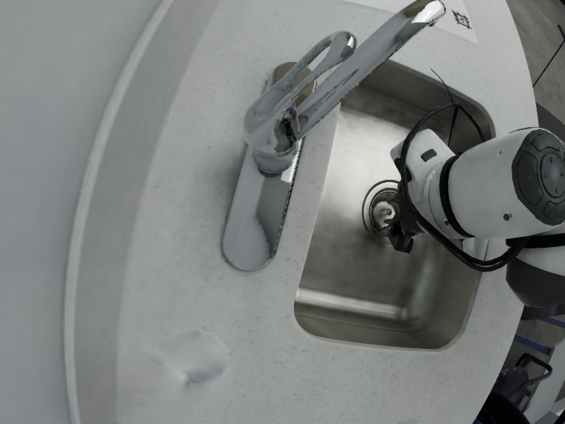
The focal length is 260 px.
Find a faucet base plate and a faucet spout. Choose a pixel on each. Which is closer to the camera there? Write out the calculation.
Faucet base plate: pixel (268, 212), depth ≈ 26.9 cm
Faucet spout: pixel (333, 93), depth ≈ 20.8 cm
Comparison: 20.8 < 26.9
Closer to the camera: faucet spout
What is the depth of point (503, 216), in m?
0.131
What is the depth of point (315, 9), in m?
0.299
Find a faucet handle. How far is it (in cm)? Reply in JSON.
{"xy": [279, 143], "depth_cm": 19.4}
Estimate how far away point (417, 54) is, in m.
0.295
